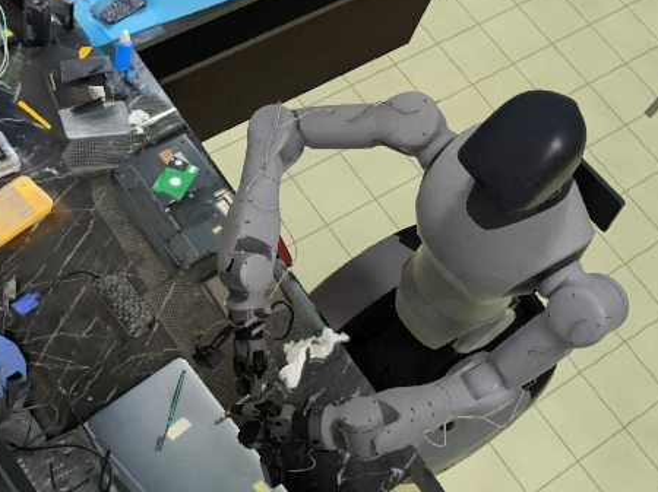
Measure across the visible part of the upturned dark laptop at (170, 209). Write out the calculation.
Actual size ≈ 22.0 cm
Opposite edges: (143, 229), (218, 175)
Size in pixels = sqrt((218 - 143)^2 + (229 - 175)^2) = 92 px
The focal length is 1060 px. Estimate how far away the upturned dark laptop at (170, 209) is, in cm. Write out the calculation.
Depth = focal length * actual size / size in pixels = 1060 * 22.0 / 92 = 253.5 cm
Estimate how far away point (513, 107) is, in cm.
169.0
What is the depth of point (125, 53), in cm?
251.6
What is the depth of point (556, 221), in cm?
189.3
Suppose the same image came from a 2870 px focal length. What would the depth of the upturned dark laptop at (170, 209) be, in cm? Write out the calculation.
Depth = focal length * actual size / size in pixels = 2870 * 22.0 / 92 = 686.3 cm
